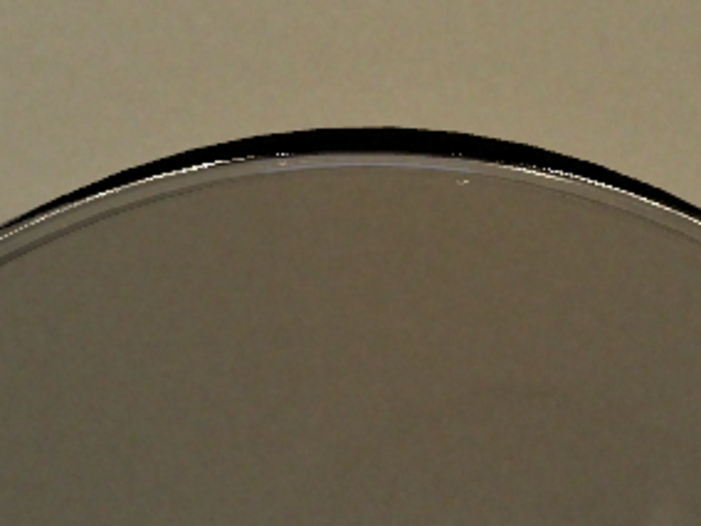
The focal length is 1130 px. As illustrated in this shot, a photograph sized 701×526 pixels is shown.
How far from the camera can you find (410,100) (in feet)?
0.684

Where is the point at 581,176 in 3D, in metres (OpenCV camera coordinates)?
(0.014, -0.005, 0.068)

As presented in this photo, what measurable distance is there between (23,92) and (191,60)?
0.031m

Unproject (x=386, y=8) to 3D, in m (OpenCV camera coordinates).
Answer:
(0.007, -0.051, 0.226)

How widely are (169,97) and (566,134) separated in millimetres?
73

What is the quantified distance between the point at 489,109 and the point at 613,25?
1.41 inches

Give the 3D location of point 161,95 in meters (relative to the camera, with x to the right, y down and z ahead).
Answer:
(-0.035, -0.031, 0.210)

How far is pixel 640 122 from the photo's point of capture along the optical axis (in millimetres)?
204

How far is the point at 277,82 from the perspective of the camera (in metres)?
0.212

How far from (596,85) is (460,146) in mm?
149

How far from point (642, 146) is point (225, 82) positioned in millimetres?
77

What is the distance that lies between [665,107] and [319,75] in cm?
6.4

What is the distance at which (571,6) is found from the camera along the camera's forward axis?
226 mm

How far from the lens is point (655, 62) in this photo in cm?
21.5

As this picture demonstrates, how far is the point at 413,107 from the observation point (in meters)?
0.207

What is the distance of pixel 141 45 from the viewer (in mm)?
219

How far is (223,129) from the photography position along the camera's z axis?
0.204 m

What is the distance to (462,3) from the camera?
0.744 ft
